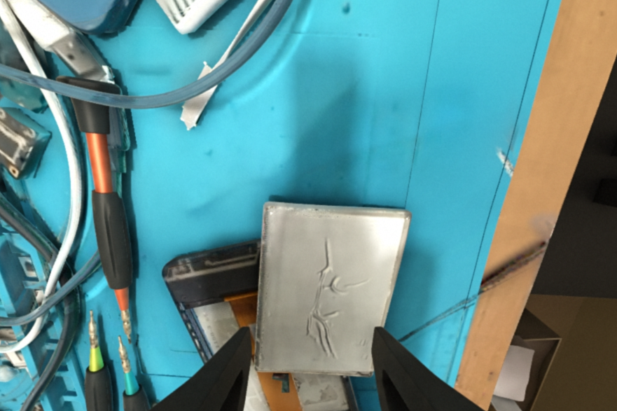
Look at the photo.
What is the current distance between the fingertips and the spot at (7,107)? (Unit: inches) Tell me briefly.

6.0 inches in a straight line.

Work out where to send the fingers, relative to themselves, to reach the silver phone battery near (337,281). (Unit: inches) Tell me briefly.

Head 0.4 inches to the right, 0.6 inches up and 0.7 inches forward.

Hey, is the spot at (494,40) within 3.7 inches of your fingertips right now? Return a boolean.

false

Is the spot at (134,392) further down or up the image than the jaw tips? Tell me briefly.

The spot at (134,392) is further down in the image.

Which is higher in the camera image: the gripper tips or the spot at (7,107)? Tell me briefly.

In the camera image, the spot at (7,107) appears higher than the gripper tips.

